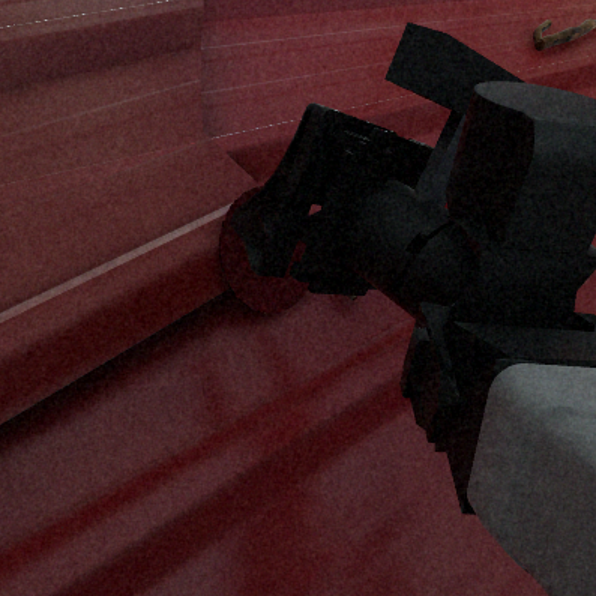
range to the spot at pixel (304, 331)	45.3 centimetres
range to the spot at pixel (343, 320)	47.2 centimetres
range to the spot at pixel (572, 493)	12.7 centimetres
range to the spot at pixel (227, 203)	47.8 centimetres
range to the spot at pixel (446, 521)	38.2 centimetres
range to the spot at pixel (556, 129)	18.6 centimetres
